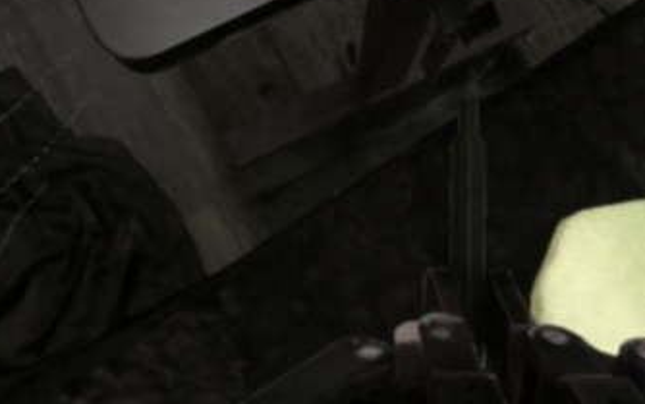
farther from viewpoint the spot at pixel 290,6 vs the spot at pixel 636,397 ... the spot at pixel 290,6
nearest to cam (the spot at pixel 476,31|the spot at pixel 89,383) ... the spot at pixel 89,383
the spot at pixel 298,287 observed depth ... 9.8 inches
distance from the spot at pixel 298,287 to the spot at pixel 253,26 ... 5.0 inches
the spot at pixel 161,397 distance to camera ... 9.5 inches
